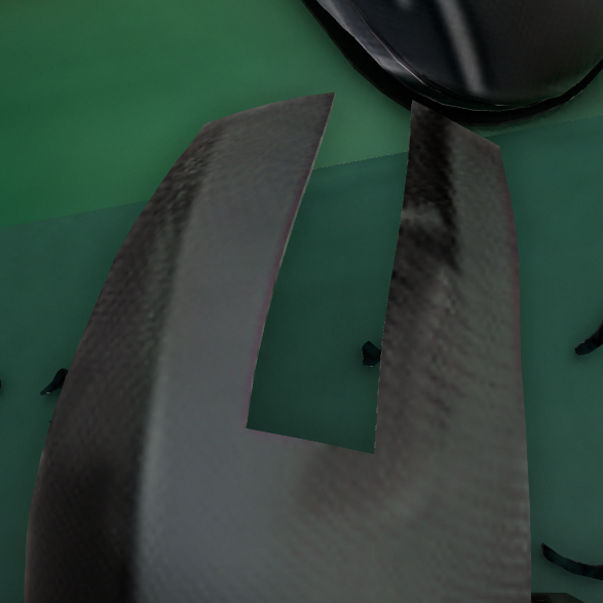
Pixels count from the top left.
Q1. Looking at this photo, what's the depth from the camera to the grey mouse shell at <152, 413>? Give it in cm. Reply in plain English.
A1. Somewhere near 8.4 cm.

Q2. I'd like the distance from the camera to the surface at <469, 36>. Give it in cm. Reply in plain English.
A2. Estimated at 12.3 cm.

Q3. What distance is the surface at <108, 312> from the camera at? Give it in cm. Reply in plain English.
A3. Roughly 9.2 cm.

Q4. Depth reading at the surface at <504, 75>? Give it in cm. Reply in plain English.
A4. The surface at <504, 75> sits about 12.8 cm away.

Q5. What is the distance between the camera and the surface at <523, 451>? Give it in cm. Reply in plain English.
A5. Depth: 8.4 cm.

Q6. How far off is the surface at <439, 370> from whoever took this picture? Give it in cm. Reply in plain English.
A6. Roughly 8.4 cm.

